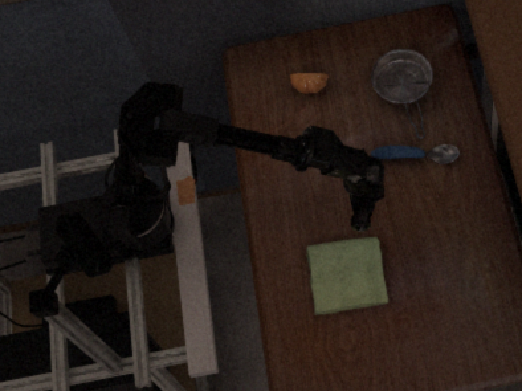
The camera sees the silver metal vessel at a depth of 1.80 m.
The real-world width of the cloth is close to 0.11 m.
